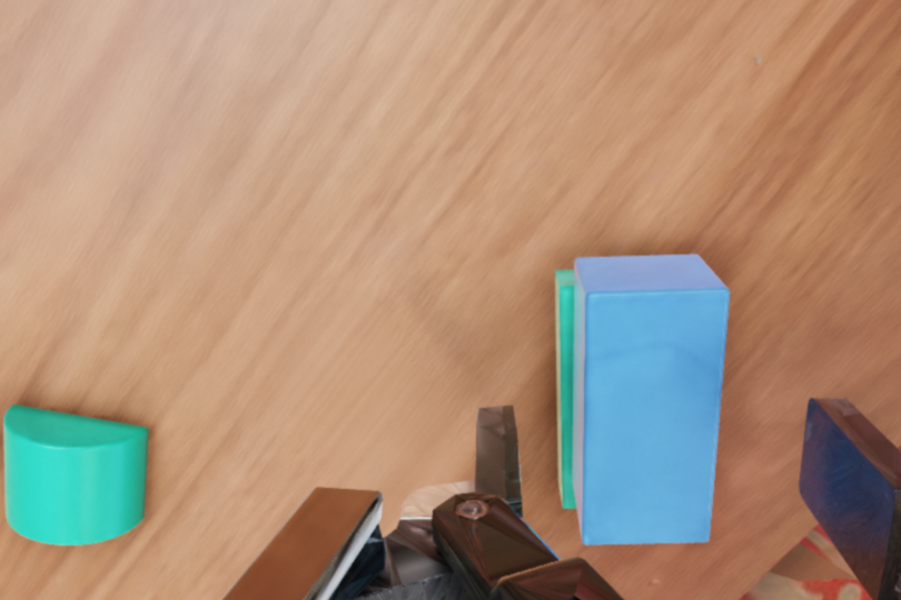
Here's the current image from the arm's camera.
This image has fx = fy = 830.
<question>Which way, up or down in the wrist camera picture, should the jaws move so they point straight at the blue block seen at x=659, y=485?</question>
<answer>Down.</answer>
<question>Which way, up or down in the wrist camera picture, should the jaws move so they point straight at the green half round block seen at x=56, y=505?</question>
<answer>Down.</answer>
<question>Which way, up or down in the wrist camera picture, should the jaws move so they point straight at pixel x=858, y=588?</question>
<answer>Down.</answer>
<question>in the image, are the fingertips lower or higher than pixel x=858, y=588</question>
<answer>Higher.</answer>
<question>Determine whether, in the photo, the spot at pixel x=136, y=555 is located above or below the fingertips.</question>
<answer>Below.</answer>
